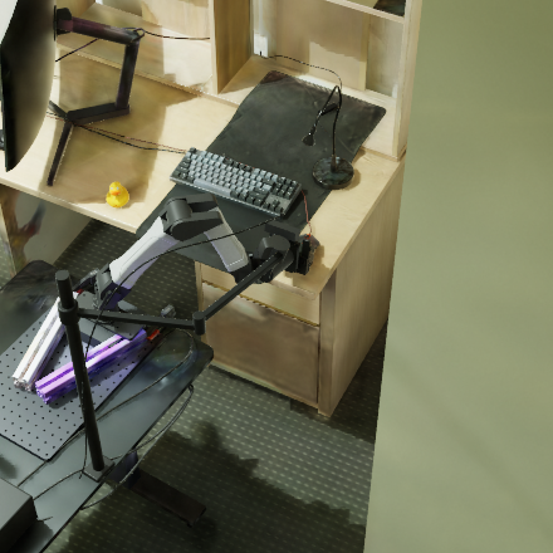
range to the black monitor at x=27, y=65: 10 ft.
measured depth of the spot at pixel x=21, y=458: 9 ft.
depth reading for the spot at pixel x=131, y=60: 12 ft.
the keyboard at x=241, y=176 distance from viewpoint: 11 ft.
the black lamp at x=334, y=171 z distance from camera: 11 ft.
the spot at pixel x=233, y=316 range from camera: 12 ft.
